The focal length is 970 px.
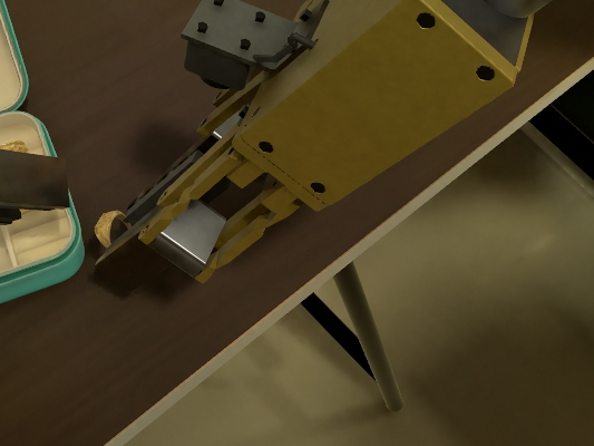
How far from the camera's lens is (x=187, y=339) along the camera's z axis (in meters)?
0.49

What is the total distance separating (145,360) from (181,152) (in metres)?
0.12

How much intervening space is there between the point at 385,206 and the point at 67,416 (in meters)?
0.20

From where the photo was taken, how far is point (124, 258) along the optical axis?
0.43 metres

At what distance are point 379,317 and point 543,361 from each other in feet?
0.73

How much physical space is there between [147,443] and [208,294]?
76.8cm

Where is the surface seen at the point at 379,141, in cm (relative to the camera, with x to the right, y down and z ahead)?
(2.6, -2.6, 30.2)

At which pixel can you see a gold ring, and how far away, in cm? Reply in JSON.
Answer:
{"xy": [103, 229], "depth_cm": 44.8}

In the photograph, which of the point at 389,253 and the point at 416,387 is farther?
the point at 389,253

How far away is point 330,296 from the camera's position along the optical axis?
132.0 cm

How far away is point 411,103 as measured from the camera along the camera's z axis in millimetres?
287

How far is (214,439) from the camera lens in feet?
4.00

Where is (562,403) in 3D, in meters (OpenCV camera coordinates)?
(0.343, 0.233, 1.252)

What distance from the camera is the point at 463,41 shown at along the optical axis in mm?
265

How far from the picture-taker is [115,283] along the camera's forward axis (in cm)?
50.3

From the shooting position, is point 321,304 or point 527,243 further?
point 527,243

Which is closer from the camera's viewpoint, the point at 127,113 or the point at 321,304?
the point at 127,113

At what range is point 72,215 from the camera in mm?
495
